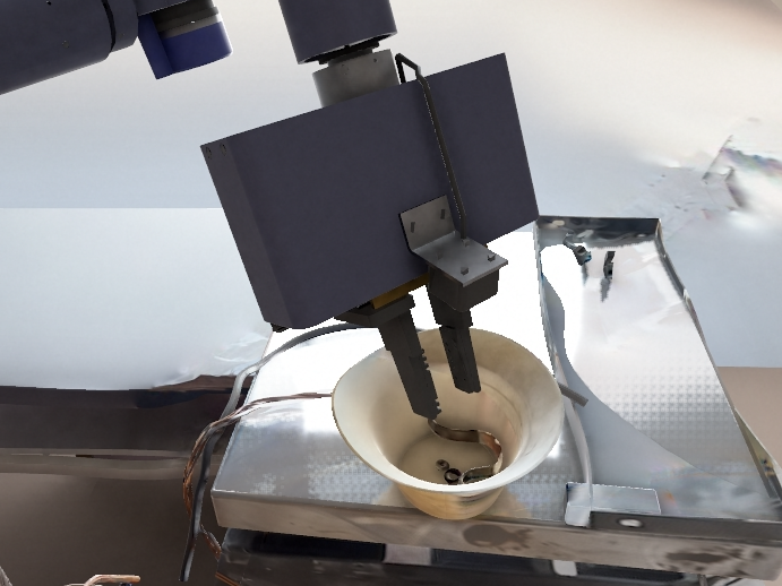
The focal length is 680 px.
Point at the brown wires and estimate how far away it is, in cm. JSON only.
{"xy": [197, 450], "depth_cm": 54.8}
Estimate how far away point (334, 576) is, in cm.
53.2
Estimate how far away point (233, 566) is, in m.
0.539
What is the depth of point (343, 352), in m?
0.615
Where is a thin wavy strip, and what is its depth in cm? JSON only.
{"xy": [479, 473], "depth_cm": 47.5}
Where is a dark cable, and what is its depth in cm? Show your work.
Pixel: (182, 575)
Endpoints: (178, 580), (216, 430)
Apparent size = √((216 − 178)² + (580 − 430)²) = 155 px
True size ≈ 13.0 cm
Distance from the camera = focal length × true size / apparent size = 680 × 13.0 / 155 = 57.0 cm
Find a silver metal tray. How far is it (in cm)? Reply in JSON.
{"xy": [711, 505], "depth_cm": 46.1}
